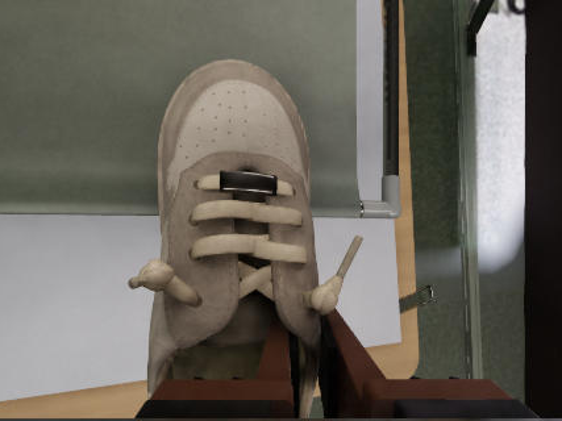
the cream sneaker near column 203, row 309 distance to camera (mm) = 85
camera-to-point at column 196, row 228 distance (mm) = 94
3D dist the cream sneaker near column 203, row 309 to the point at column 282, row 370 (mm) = 28
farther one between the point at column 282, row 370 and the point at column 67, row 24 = point at column 67, row 24
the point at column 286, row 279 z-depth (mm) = 91
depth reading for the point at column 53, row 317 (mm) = 336
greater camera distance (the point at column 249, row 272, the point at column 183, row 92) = point at column 183, row 92
